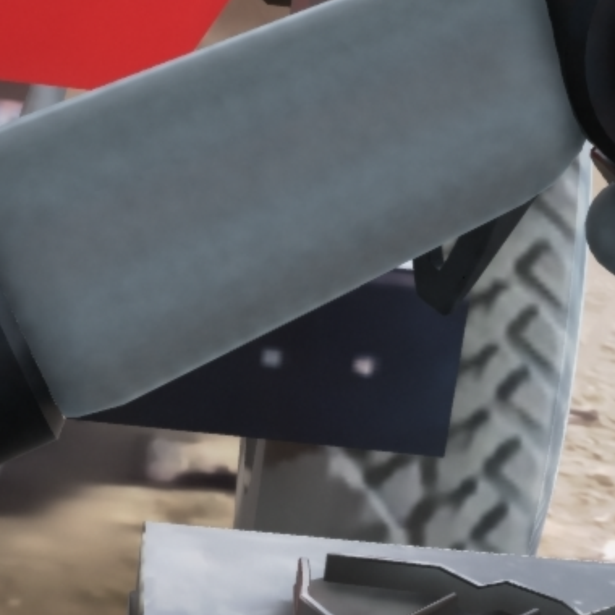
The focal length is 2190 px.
* **point <394, 20> z-depth (inches):** 17.0
* **point <596, 44> camera distance (inches):** 16.8
* **distance camera to point <91, 251> (inches):** 16.3
* **point <347, 106> camera distance (inches):** 16.7
* **point <156, 209> depth value (inches):** 16.4
* **point <614, 154> depth (from camera) (inches):** 17.3
